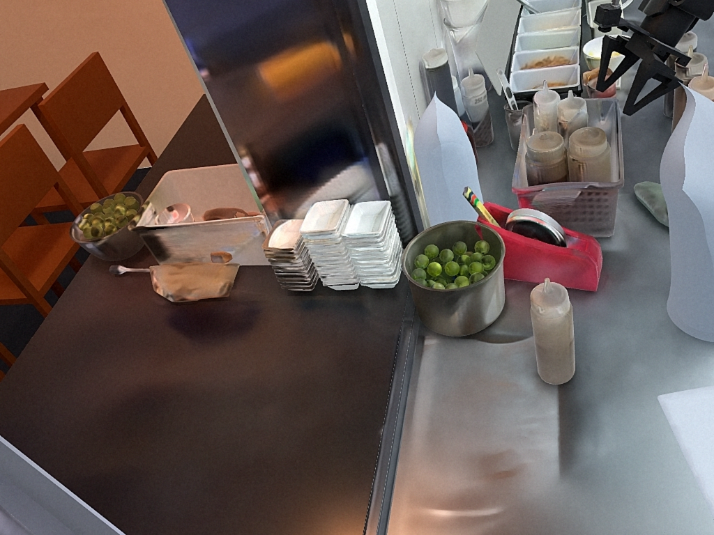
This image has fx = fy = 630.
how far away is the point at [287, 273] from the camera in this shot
About 104.9 cm.
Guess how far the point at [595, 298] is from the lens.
About 96.5 cm.
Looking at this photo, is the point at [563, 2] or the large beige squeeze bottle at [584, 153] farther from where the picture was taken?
The point at [563, 2].
